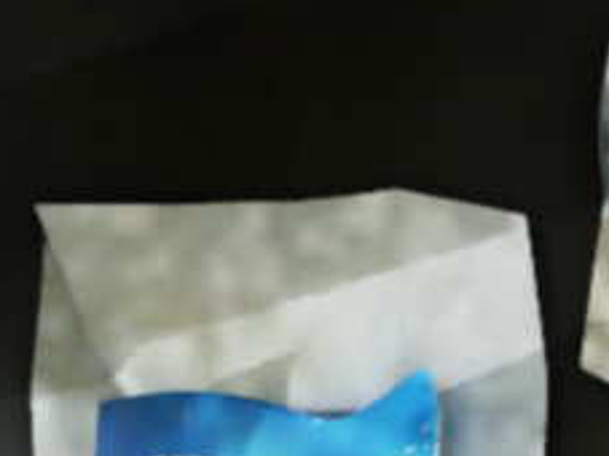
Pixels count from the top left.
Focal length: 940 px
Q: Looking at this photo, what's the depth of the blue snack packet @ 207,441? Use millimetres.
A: roughly 289 mm
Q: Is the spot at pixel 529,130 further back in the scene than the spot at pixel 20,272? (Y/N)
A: N
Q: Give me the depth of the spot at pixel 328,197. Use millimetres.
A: roughly 293 mm
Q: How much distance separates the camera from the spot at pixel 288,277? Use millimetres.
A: roughly 295 mm
